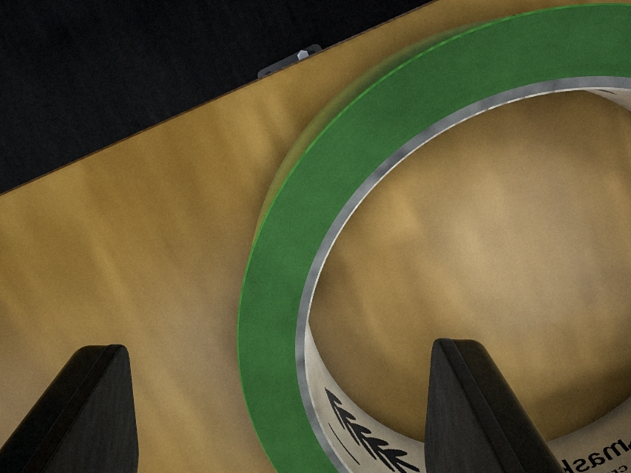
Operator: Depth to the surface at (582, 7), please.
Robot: approx. 7.2 cm
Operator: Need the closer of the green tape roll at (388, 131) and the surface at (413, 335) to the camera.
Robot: the green tape roll at (388, 131)
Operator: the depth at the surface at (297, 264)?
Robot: approx. 8.2 cm
